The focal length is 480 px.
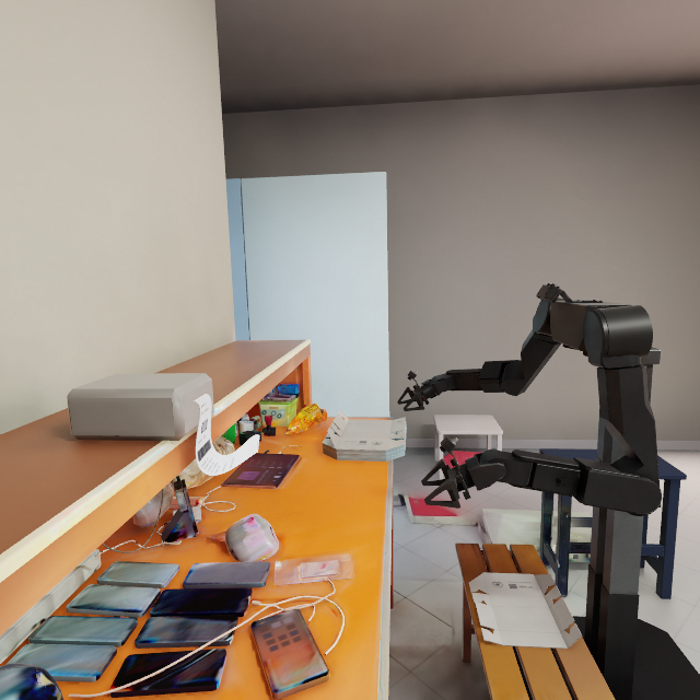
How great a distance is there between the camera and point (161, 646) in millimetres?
794

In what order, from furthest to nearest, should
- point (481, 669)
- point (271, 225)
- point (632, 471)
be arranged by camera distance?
1. point (271, 225)
2. point (481, 669)
3. point (632, 471)

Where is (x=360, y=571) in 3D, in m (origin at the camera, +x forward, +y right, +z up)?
(0.990, 0.021, -0.457)

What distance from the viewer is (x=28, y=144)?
0.92 metres

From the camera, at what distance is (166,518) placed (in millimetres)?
1231

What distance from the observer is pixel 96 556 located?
1.01 metres

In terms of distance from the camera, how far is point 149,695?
70.3 cm

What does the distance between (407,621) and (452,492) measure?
1.29 meters

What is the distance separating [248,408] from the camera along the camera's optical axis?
1205 mm

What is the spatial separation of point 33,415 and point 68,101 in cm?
67.1

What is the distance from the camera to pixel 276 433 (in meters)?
1.89

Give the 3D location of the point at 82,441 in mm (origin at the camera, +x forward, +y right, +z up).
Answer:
(799, -446, -152)

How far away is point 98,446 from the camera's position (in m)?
0.77

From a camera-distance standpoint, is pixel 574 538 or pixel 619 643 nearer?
pixel 619 643

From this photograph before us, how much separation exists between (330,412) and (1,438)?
249.5 centimetres

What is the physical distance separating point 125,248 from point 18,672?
3.057ft

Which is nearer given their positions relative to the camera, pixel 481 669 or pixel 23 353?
pixel 23 353
